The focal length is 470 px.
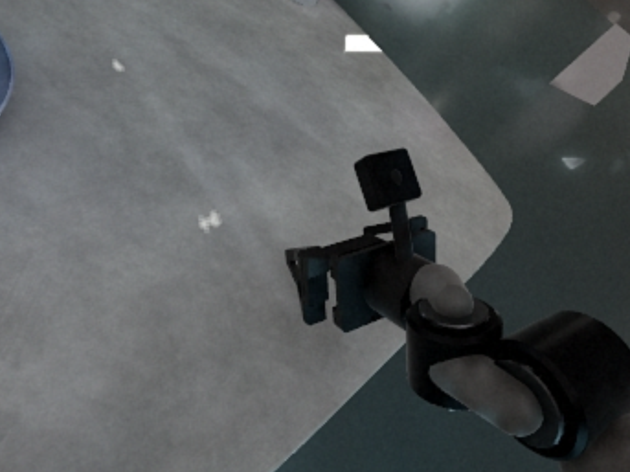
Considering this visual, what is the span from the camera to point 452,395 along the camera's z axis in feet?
0.914

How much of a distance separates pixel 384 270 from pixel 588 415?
16.6 cm

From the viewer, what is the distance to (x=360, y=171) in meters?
0.360

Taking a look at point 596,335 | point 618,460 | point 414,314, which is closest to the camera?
point 618,460

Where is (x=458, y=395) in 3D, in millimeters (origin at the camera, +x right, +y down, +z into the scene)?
(80, 88, 272)

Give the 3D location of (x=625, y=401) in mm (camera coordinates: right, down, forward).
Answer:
(158, 83, 249)

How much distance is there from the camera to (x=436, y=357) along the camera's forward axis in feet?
0.923

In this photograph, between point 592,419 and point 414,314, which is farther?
point 414,314

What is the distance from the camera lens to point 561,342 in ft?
0.829

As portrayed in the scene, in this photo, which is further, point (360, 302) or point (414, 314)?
point (360, 302)

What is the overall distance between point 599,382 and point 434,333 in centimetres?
8.3

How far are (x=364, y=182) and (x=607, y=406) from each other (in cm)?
20.2

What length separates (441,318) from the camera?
286 mm

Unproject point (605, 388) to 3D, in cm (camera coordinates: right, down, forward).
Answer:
(14.4, 7.4, 24.2)

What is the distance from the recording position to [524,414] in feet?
0.800

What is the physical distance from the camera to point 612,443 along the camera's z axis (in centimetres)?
23.9

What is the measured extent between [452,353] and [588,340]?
70mm

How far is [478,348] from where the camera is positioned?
27.4 cm

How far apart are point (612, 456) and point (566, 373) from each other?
4.2cm

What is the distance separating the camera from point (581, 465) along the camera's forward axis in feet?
0.803

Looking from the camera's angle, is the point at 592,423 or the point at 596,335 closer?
the point at 592,423

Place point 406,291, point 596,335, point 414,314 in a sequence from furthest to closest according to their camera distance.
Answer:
point 406,291
point 414,314
point 596,335

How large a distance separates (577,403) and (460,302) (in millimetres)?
76
